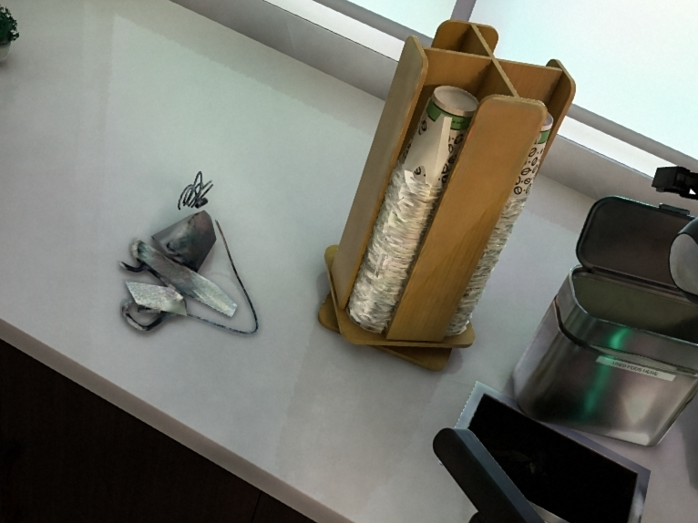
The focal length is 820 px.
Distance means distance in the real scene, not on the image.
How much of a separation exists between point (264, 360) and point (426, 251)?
29.0 cm

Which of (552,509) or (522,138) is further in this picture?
(552,509)

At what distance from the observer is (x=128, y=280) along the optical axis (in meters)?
1.26

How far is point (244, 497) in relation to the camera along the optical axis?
1135 millimetres

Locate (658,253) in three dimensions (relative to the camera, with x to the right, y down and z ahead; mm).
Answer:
(451, -11, 1196)

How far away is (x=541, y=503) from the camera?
4.450 ft

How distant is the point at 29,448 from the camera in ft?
4.35

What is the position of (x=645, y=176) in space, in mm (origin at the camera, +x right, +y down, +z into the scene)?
(625, -179, 1726)

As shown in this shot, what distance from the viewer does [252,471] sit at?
1076 mm

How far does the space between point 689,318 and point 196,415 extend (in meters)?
0.74

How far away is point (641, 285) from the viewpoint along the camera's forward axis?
1.20m

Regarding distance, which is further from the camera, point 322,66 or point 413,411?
point 322,66

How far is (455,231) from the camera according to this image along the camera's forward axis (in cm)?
112.7

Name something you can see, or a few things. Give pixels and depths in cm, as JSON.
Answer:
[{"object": "wooden paper cup dispenser", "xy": [488, 189], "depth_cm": 108.6}, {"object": "paper cups", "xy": [390, 254], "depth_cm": 115.9}, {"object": "gadget", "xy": [176, 241], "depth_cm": 127.8}]

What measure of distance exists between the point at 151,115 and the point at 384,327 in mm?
694

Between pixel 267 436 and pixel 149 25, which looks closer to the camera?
pixel 267 436

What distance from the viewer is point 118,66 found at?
5.661 feet

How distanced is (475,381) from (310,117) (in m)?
0.74
